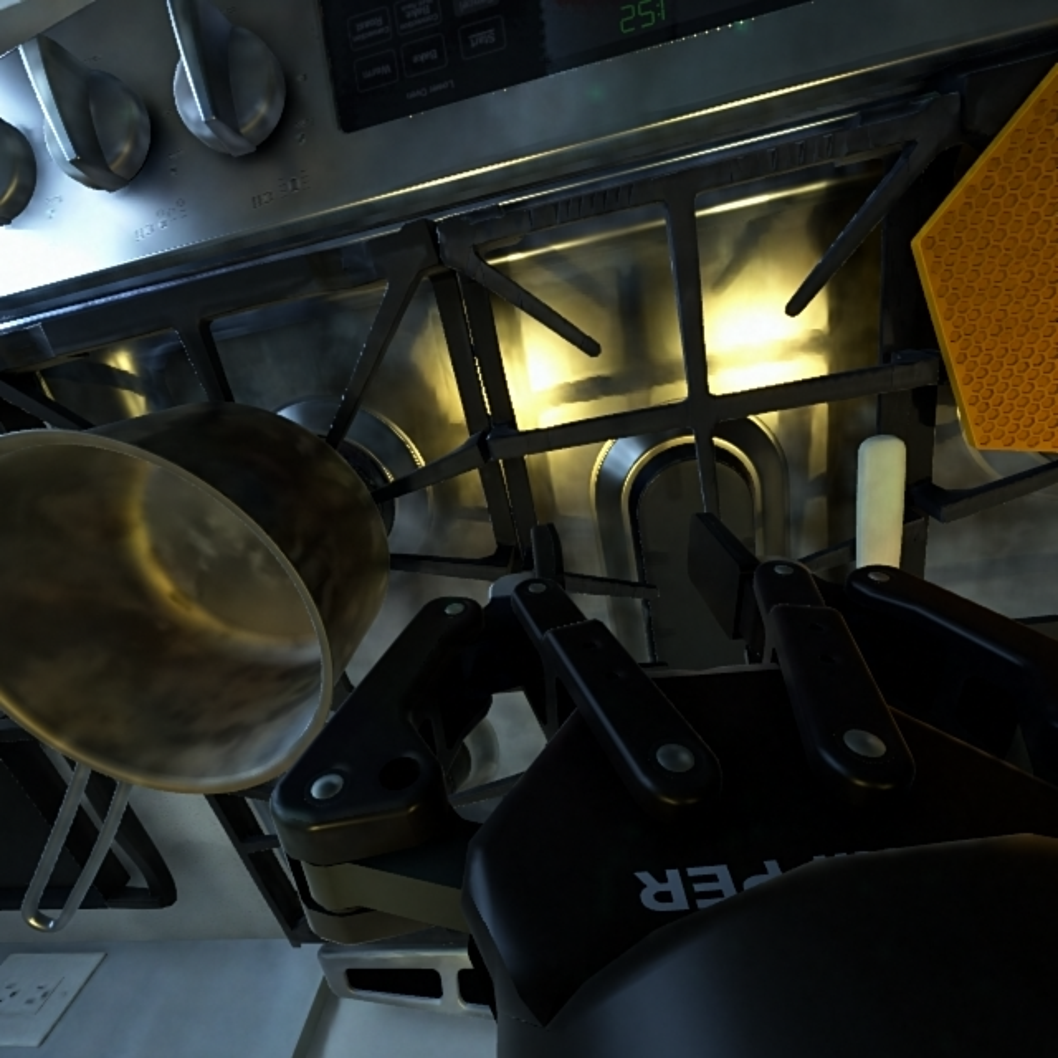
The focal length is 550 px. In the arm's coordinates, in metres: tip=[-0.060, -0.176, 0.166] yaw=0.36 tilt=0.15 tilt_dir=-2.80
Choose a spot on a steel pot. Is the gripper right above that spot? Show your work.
Steel pot: at (185, 629)
Where the gripper would land: (606, 414)
Offset right in the image ≈ -0.253 m
Offset up in the image ≈ -0.100 m
Image right, in the arm's axes = (cos(yaw), sin(yaw)) = (cos(0.36), sin(0.36)) = (0.936, 0.352)
Image up, in the arm's axes = (-sin(yaw), cos(yaw)) = (-0.352, 0.936)
Move = offset right · image right + offset up · image up = -0.253 · (0.936, 0.352) + (-0.100) · (-0.352, 0.936) = (-0.202, -0.183) m
New position = tip + move = (-0.060, -0.176) + (-0.202, -0.183) = (-0.262, -0.359) m
Distance to move = √((-0.202)² + (-0.183)²) = 0.273 m
Lined up (within 0.02 m)? 0.273 ≥ 0.02, so no
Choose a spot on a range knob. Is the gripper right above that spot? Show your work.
Range knob: at (215, 98)
Where the gripper would land: (606, 414)
Offset right in the image ≈ -0.166 m
Offset up in the image ≈ 0.158 m
Image right, in the arm's axes = (cos(yaw), sin(yaw)) = (cos(0.36), sin(0.36)) = (0.936, 0.352)
Image up, in the arm's axes = (-sin(yaw), cos(yaw)) = (-0.352, 0.936)
Move = offset right · image right + offset up · image up = -0.166 · (0.936, 0.352) + 0.158 · (-0.352, 0.936) = (-0.211, 0.089) m
New position = tip + move = (-0.060, -0.176) + (-0.211, 0.089) = (-0.271, -0.087) m
Distance to move = √((-0.211)² + 0.089²) = 0.229 m
Lined up (within 0.02 m)? 0.229 ≥ 0.02, so no
